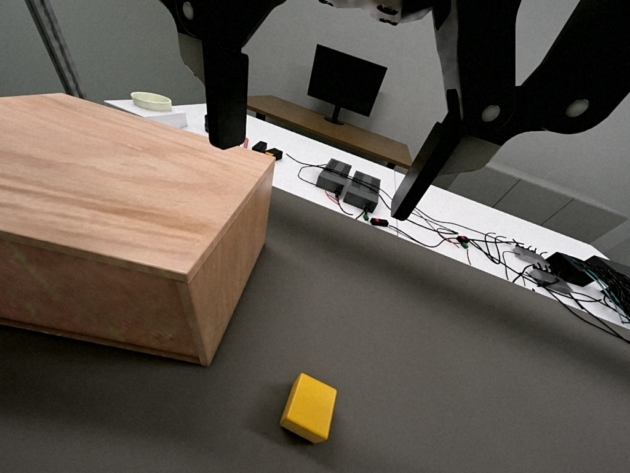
camera range to the surface at x=145, y=403	23.5 cm
depth diff the yellow block at x=315, y=409 - the surface at x=197, y=71	14.8 cm
extra depth of the dark grey vented box at x=355, y=195 over the surface at x=231, y=157	40.9 cm
